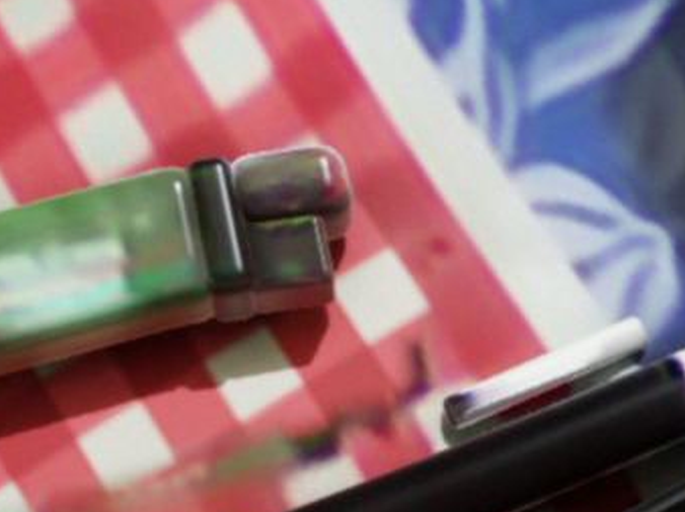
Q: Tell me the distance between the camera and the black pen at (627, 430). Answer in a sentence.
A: The depth of the black pen at (627, 430) is 48.3 cm.
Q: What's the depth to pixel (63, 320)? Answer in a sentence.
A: From where the picture was taken, pixel (63, 320) is about 48.7 cm away.
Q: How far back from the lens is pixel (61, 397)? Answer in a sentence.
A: From the viewpoint of this photo, pixel (61, 397) is 49.6 cm away.
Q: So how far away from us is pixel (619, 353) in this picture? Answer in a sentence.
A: Pixel (619, 353) appears at a camera distance of 49.2 cm.
